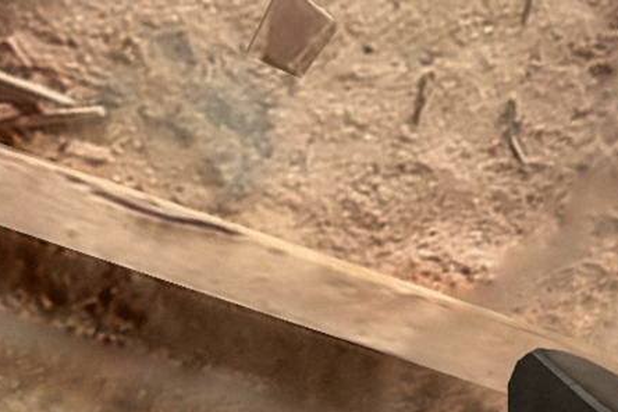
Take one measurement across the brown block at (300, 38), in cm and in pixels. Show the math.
Real size ≈ 4.6 cm
Edge pixels: (261, 19), (322, 49)
Size in pixels = √((322 - 261)² + (49 - 19)²) = 68 px
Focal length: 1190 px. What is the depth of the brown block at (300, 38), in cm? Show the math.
Depth = focal length × real size / size in pixels = 1190 × 4.6 / 68 = 80.5 cm
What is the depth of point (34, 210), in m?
0.851
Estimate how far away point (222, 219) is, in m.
0.872
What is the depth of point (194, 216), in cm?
85.7
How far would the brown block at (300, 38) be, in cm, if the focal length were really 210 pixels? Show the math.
Depth = focal length × real size / size in pixels = 210 × 4.6 / 68 = 14.2 cm
